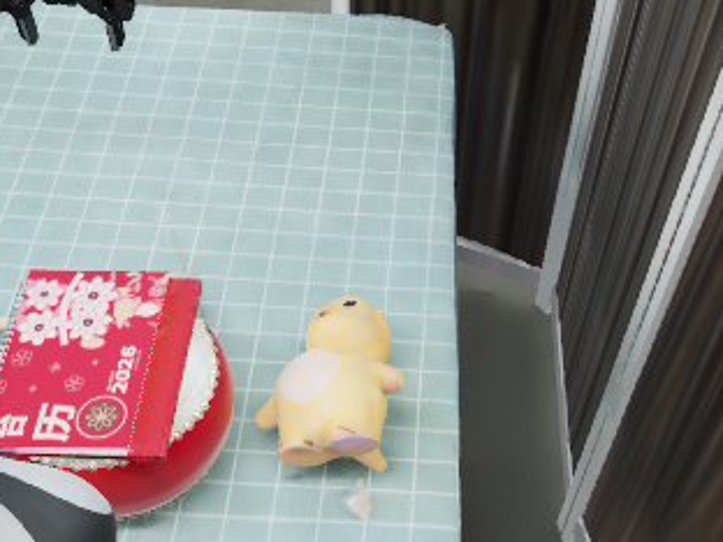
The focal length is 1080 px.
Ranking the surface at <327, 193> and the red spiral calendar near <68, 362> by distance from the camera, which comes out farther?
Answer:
It would be the surface at <327, 193>.
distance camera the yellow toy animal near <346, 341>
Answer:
Roughly 117.4 centimeters.
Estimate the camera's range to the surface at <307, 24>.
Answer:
The camera is 165.1 centimeters from the surface at <307, 24>.
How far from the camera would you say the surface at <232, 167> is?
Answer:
The surface at <232, 167> sits about 146.7 centimeters away.
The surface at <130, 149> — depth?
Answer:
149.1 centimeters, roughly.
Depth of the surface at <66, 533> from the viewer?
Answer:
The surface at <66, 533> sits about 74.9 centimeters away.
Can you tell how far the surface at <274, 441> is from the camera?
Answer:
Around 120.0 centimeters.
